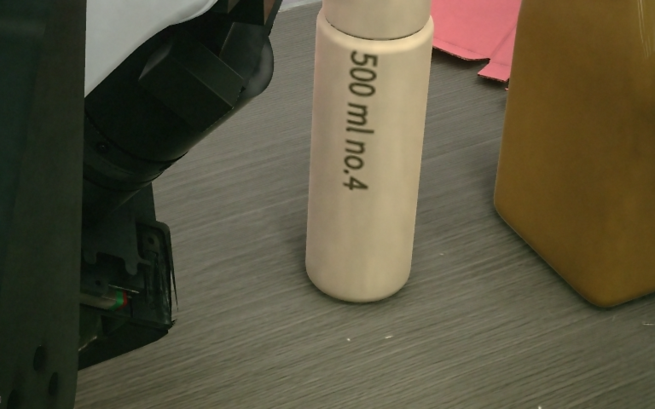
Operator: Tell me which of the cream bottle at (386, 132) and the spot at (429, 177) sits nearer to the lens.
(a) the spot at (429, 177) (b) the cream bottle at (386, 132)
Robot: b
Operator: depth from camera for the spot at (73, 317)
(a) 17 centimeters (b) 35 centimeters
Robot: b
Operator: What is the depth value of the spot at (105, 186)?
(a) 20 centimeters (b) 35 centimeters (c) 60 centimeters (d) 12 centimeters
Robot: c
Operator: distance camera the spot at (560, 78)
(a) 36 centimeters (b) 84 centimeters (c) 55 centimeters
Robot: b
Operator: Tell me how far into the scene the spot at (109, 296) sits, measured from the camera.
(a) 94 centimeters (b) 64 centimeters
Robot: b
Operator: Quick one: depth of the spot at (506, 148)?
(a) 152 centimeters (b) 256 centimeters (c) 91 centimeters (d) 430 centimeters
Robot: c
